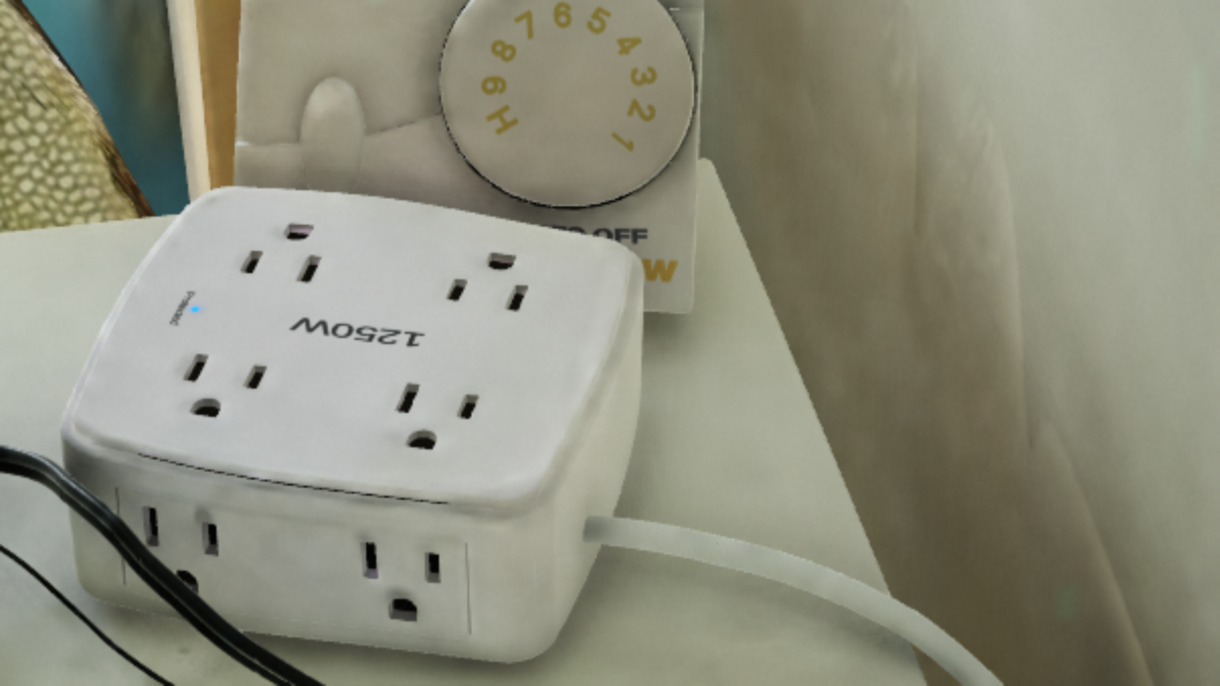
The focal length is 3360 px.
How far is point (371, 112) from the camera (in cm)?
75.4
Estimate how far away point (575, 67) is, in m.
0.742
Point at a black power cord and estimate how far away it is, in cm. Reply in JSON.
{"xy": [181, 599], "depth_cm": 62.9}
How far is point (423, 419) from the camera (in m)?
0.667
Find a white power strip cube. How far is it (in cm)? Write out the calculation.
Position in the image: (417, 419)
Endpoints: (77, 382), (631, 456)
Size in pixels = sqrt((631 - 77)^2 + (456 - 382)^2) = 559 px
Real size: about 11.5 cm
Distance from the camera = focal length * real size / size in pixels = 3360 * 11.5 / 559 = 69.1 cm
